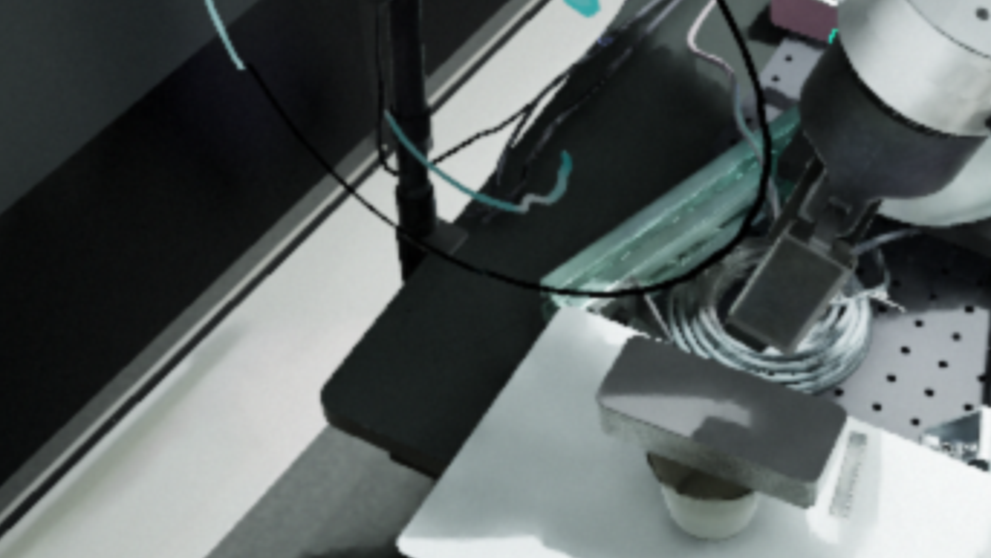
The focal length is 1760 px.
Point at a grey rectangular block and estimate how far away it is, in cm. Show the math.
Position in the image: (781, 429)
Opposite edges: (604, 375), (834, 461)
Span in pixels = sqrt((834 - 604)^2 + (461 - 375)^2) = 246 px
Actual span ≈ 13.2 cm
Distance from the camera = focal length * actual span / span in pixels = 1760 * 13.2 / 246 = 94.4 cm
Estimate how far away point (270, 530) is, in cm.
196.1
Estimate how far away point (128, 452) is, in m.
2.049
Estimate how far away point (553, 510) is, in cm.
100.7
